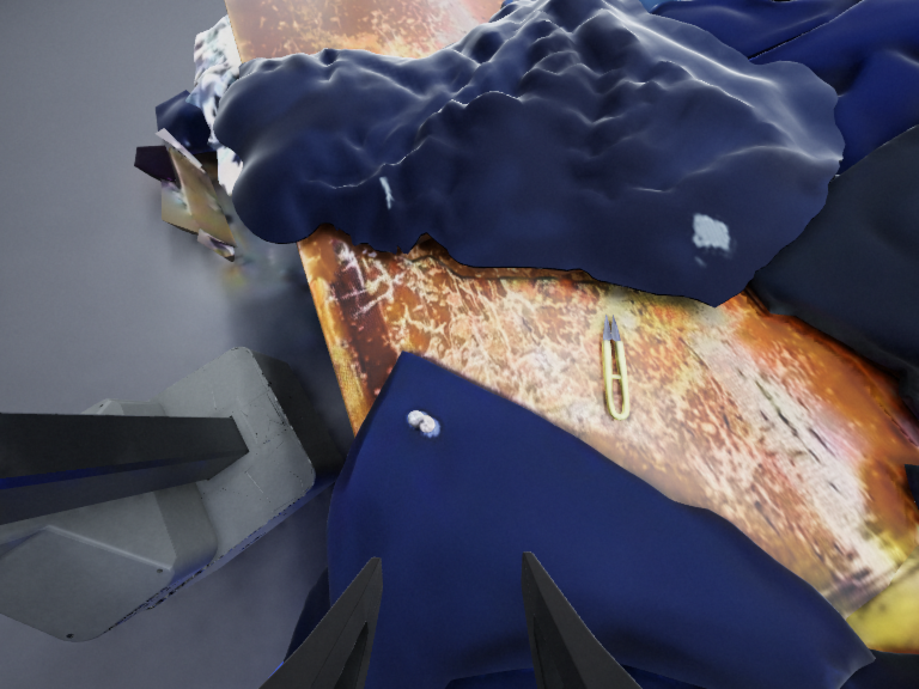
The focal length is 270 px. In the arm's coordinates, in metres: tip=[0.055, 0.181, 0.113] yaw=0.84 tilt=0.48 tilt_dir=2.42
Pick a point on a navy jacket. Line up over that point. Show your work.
Navy jacket: pixel (600, 178)
Where the gripper would land: (457, 485)
Offset right in the image ≈ 0.138 m
Offset up in the image ≈ 0.276 m
Image right, in the arm's axes = (cos(yaw), sin(yaw)) = (cos(0.84), sin(0.84)) = (0.667, 0.745)
Image up, in the arm's axes = (-sin(yaw), cos(yaw)) = (-0.745, 0.667)
Move = offset right * image right + offset up * image up = 0.138 * (0.667, 0.745) + 0.276 * (-0.745, 0.667) = (-0.114, 0.287) m
Target = tip + move = (0.055, 0.181) + (-0.114, 0.287) = (-0.059, 0.468) m
Distance to move = sqrt((-0.114)^2 + 0.287^2) = 0.309 m
Lined up before the move (within 0.02 m)? 0.309 >= 0.02, so no
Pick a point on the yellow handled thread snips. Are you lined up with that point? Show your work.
Yellow handled thread snips: pixel (620, 352)
Where the gripper would land: (457, 485)
Offset right in the image ≈ 0.163 m
Offset up in the image ≈ 0.116 m
Image right, in the arm's axes = (cos(yaw), sin(yaw)) = (cos(0.84), sin(0.84)) = (0.667, 0.745)
Image up, in the arm's axes = (-sin(yaw), cos(yaw)) = (-0.745, 0.667)
Move = offset right * image right + offset up * image up = 0.163 * (0.667, 0.745) + 0.116 * (-0.745, 0.667) = (0.022, 0.199) m
Target = tip + move = (0.055, 0.181) + (0.022, 0.199) = (0.077, 0.380) m
Distance to move = sqrt(0.022^2 + 0.199^2) = 0.200 m
Lined up (within 0.02 m)? 0.200 >= 0.02, so no
